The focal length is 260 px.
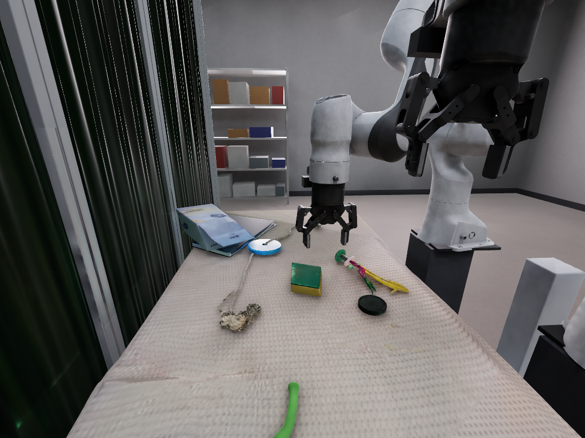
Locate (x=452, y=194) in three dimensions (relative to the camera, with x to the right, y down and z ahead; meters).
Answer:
(0.481, -0.073, 0.786)

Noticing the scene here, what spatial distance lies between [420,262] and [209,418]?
0.777 meters

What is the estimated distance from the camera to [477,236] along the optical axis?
2.726ft

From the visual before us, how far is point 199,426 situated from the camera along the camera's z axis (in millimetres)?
332

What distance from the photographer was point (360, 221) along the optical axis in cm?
106.5

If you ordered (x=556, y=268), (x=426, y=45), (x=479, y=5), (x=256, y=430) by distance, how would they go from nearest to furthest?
1. (x=479, y=5)
2. (x=426, y=45)
3. (x=256, y=430)
4. (x=556, y=268)

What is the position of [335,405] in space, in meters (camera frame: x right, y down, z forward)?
(0.058, 0.255, 0.358)

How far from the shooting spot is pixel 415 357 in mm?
432

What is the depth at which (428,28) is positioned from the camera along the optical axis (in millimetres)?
300

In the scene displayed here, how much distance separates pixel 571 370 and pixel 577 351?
0.114ft

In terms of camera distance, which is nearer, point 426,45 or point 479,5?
point 479,5

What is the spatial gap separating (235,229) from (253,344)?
1.265 ft

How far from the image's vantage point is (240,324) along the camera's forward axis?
479mm

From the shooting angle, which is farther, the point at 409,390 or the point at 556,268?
the point at 556,268

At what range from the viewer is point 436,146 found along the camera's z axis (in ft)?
2.632

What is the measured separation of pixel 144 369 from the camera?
0.412 m

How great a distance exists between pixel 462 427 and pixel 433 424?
0.034 metres
